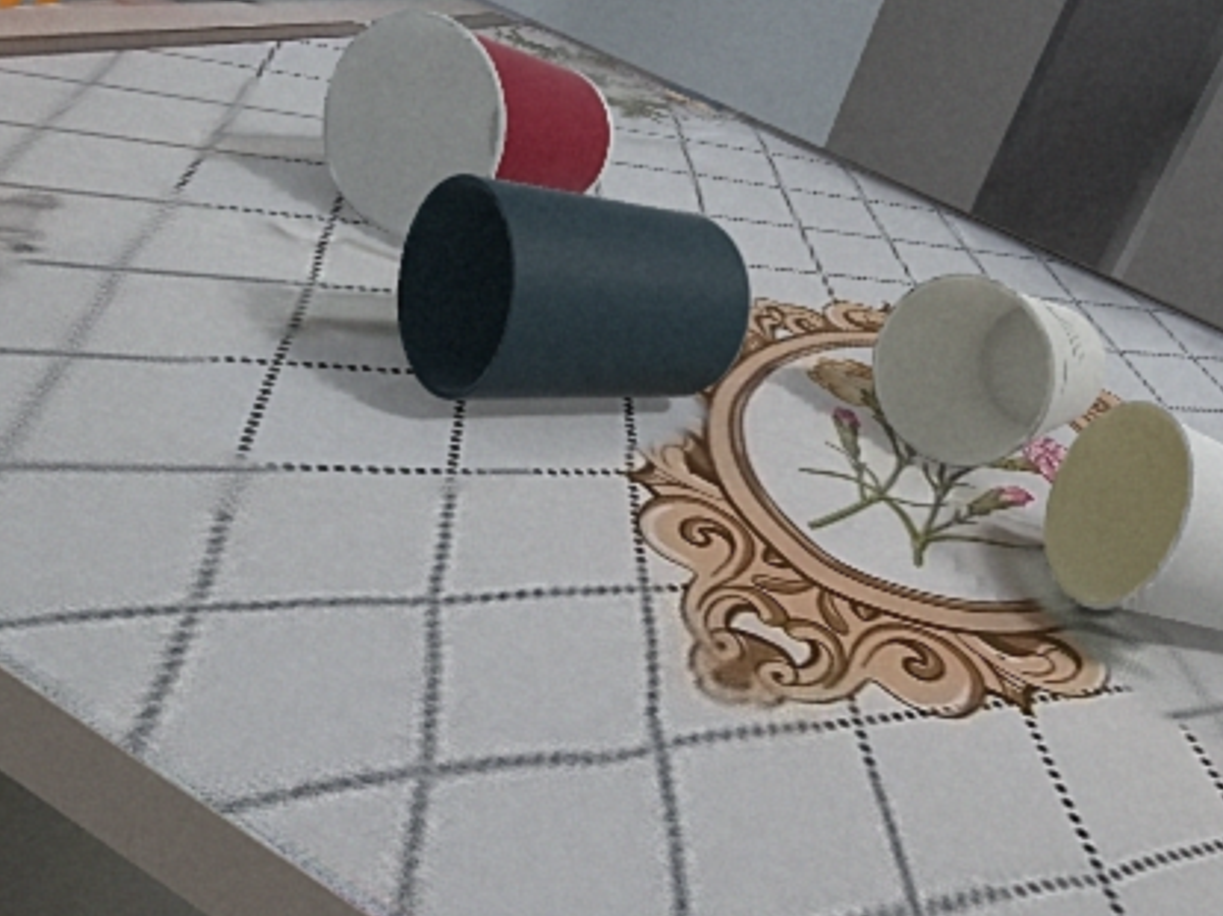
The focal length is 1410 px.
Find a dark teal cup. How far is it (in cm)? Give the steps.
Pixel: (475, 284)
Endpoints: (397, 287), (750, 287)
Apparent size = 750 - 397 = 353 px
Physical size ≈ 11.9 cm
Depth = focal length · physical size / apparent size = 1410 · 11.9 / 353 = 47.5 cm
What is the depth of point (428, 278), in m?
0.478
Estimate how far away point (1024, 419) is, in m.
0.597
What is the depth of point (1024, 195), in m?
1.304
